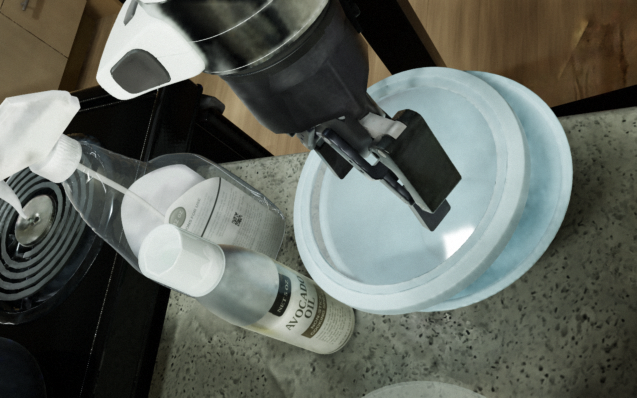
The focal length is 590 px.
(1) Check whether the bottle at (177, 249) measures more than 0.6 inches from side to side. Write 1 for yes and 0 for no.
Solution: 1
(2) What's the overall length of the bottle at (177, 249)? Don't use digits.
Solution: two inches
